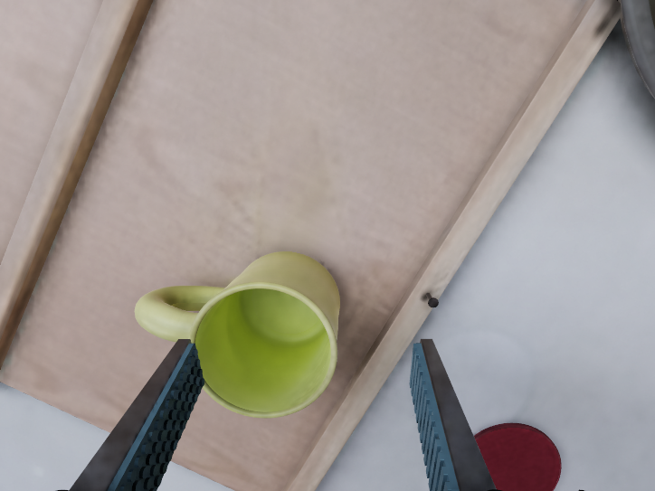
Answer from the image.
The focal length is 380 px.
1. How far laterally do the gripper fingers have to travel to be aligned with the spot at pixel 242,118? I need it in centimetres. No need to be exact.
left by 6 cm
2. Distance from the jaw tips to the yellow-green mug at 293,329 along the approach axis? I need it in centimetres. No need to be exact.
10 cm
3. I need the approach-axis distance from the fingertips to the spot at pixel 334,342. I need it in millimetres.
25 mm
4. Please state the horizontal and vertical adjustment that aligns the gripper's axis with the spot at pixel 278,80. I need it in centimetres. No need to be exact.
left by 3 cm, then up by 10 cm
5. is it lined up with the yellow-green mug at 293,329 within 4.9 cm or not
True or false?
false
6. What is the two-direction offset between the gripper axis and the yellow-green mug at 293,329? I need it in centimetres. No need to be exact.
left by 2 cm, then down by 8 cm
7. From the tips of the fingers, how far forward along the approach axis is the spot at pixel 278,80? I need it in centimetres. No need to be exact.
16 cm
